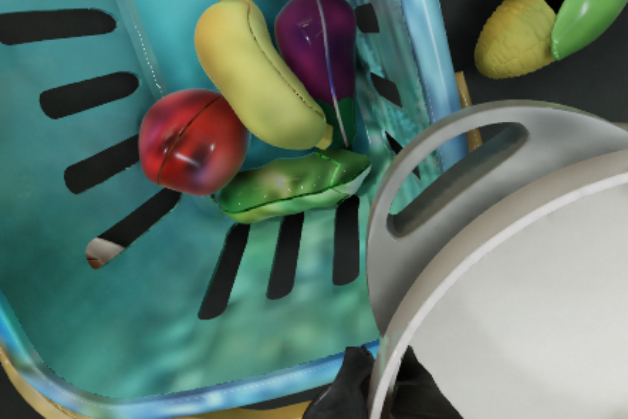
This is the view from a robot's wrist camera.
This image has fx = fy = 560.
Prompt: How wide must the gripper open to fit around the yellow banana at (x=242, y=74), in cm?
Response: 3.3 cm

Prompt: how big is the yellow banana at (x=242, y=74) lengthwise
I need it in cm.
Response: 7.8 cm

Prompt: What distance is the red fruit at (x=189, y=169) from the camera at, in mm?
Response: 261 mm

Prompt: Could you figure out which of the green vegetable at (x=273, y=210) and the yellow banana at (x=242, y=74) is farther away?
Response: The green vegetable

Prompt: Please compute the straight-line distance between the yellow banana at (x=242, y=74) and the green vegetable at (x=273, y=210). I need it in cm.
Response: 8.0 cm

